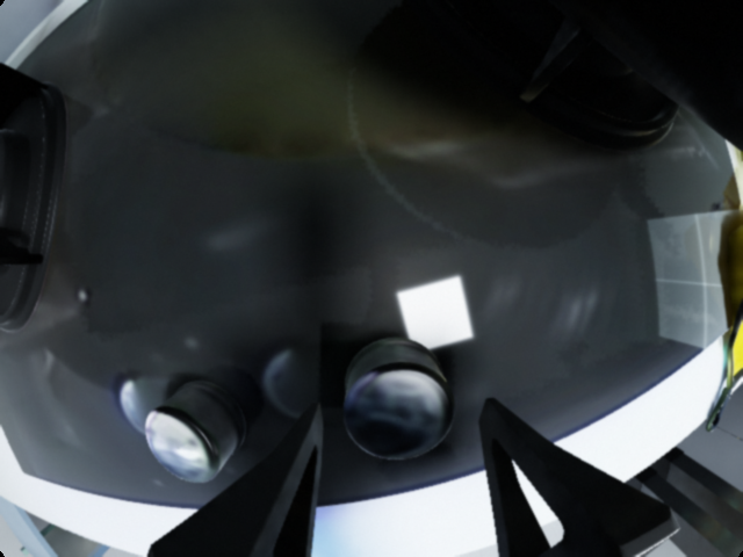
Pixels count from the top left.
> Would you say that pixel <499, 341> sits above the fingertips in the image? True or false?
True.
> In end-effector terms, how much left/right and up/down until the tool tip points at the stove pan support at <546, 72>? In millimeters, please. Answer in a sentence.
You'd go 64 mm to the right and 126 mm up.
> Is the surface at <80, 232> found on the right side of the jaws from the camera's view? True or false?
false
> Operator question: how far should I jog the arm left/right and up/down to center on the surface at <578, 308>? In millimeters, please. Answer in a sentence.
The offset is 95 mm to the right and 16 mm up.
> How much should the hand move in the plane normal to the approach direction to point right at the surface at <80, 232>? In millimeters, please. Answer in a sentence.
Aligning the claw with the surface at <80, 232> in the gripper's own frame takes 193 mm to the left and 56 mm up.
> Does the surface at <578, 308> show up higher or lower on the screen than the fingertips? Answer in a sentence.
In the image, the surface at <578, 308> appears higher than the fingertips.
